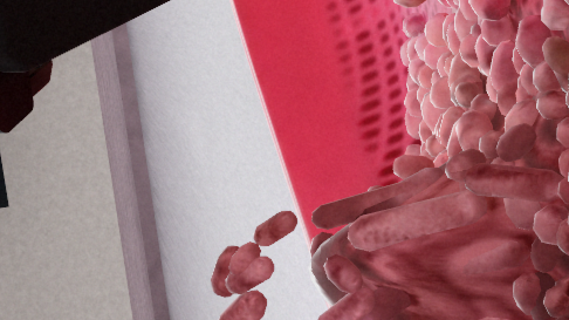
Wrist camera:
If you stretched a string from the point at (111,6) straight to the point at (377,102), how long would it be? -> Approximately 24.7 centimeters.
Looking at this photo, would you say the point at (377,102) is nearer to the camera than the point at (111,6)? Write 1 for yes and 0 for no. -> 0
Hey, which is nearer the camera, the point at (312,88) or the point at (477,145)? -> The point at (477,145) is closer.
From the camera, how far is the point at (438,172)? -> Somewhere near 36.9 centimeters.
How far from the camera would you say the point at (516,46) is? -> The camera is 35.0 centimeters from the point at (516,46).
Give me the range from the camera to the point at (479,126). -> Somewhere near 37.1 centimeters.
